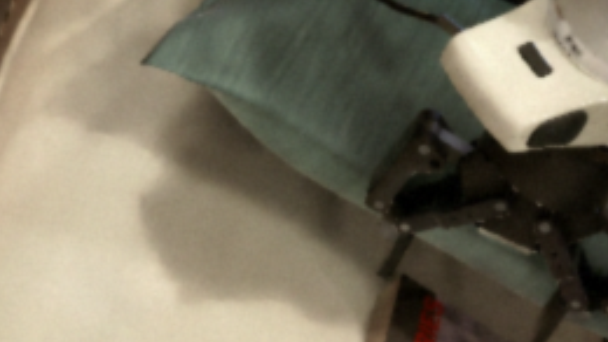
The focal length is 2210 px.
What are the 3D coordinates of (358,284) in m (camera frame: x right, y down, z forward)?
(0.032, 0.066, 1.281)

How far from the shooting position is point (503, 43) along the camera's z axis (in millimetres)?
1054

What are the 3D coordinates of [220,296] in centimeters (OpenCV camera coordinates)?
(-4.6, 6.9, 122.0)

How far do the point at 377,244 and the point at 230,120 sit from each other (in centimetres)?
11.4

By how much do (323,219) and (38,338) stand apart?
0.21 metres

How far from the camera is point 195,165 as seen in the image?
125.9cm

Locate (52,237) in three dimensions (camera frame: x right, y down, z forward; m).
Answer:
(-0.135, 0.036, 1.193)

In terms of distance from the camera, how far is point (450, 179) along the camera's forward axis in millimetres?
1175

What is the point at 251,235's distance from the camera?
125.3 centimetres

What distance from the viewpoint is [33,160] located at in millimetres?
1222

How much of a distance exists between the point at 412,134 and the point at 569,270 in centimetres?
11.1

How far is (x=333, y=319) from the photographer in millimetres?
1256

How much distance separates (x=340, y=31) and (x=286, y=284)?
0.15 metres

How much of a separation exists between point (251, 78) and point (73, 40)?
0.465 feet

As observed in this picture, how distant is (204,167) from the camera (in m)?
1.26

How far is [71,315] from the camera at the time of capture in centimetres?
116.9

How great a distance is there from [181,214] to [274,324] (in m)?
0.08

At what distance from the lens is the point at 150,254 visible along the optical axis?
121.1 cm
